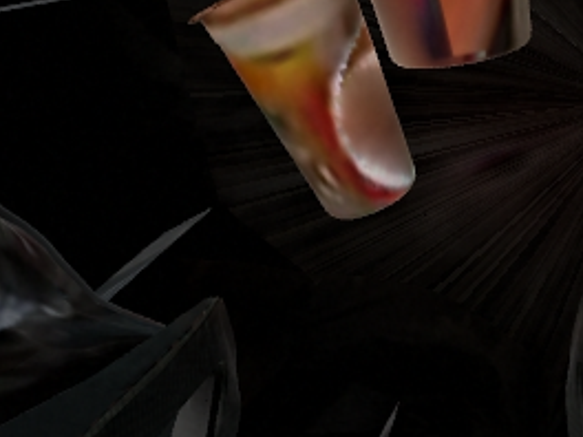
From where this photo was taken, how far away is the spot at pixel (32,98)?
Around 8.1 in
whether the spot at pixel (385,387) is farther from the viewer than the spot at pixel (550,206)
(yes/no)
Yes
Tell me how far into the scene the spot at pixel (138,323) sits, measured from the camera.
Around 6.4 in
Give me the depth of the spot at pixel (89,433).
Around 2.3 in
